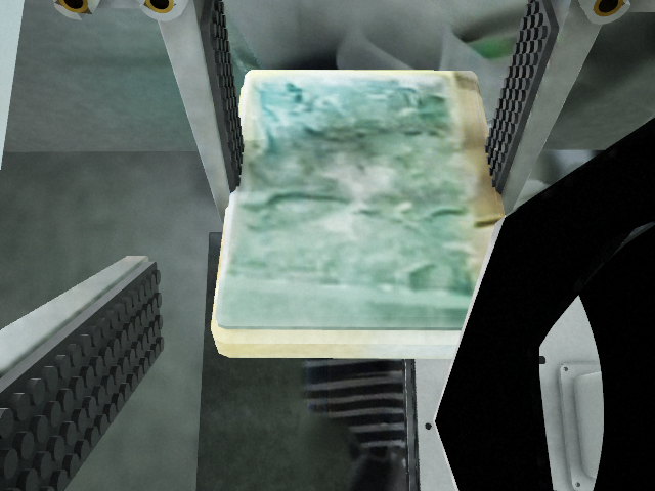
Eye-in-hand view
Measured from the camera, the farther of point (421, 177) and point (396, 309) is point (421, 177).
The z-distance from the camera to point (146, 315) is 0.12 metres.
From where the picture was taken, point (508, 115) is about 0.18 metres away.
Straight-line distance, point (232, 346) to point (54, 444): 0.09 metres.
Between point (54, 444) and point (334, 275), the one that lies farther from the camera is point (334, 275).
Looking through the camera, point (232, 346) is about 0.17 metres away.
